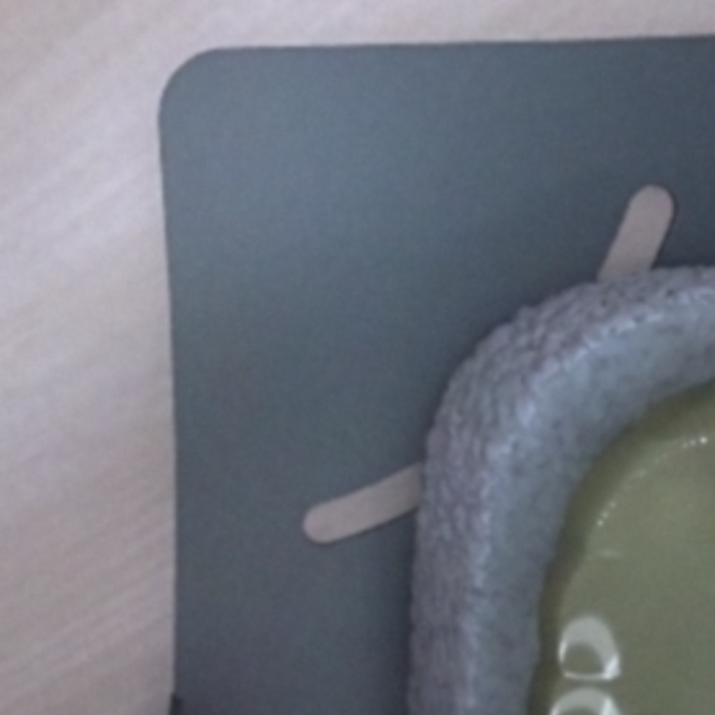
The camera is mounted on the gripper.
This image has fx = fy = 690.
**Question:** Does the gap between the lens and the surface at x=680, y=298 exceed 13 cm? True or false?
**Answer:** false

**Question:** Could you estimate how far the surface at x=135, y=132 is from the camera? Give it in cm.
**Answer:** 9.4 cm

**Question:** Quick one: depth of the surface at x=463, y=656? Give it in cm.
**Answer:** 9.1 cm

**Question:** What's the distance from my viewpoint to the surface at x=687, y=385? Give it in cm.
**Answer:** 9.1 cm

